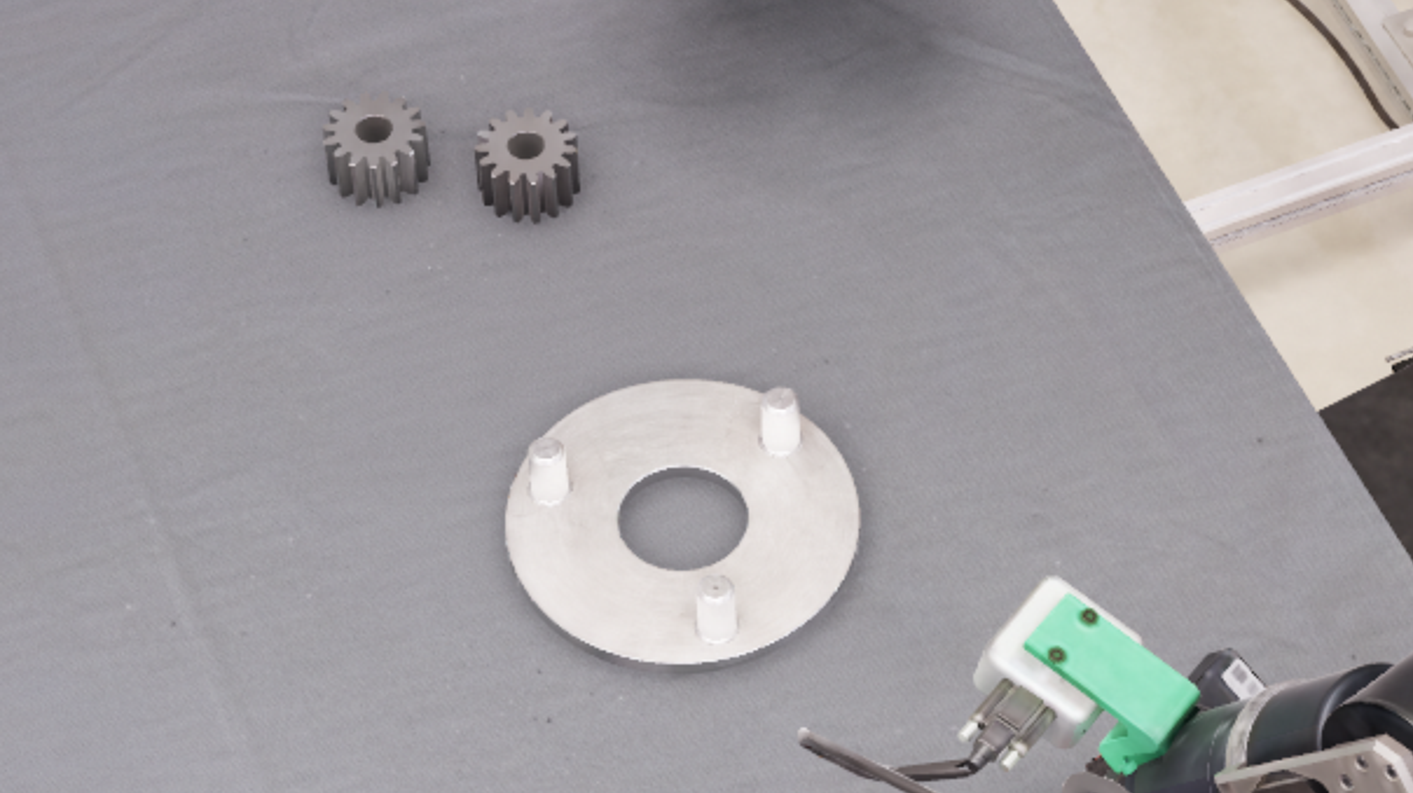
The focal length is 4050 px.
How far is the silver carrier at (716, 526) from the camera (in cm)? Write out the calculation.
Physical span ≈ 13.7 cm
Endpoints: (505, 526), (860, 526)
Apparent span = 860 − 505 = 355 px
Depth = focal length × physical span ÷ apparent span = 4050 × 13.7 ÷ 355 = 156.3 cm
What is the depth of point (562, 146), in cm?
165.8
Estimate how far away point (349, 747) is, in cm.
151.3
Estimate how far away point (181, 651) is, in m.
1.538
